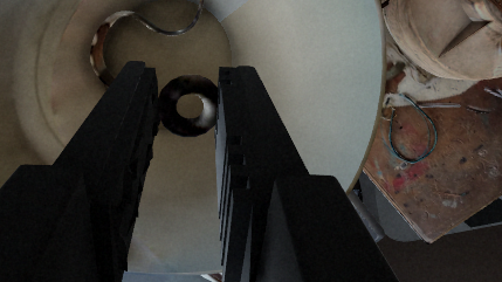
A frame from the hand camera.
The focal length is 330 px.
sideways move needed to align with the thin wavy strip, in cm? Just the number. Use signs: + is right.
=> -4.7
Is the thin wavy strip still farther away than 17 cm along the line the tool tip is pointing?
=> no
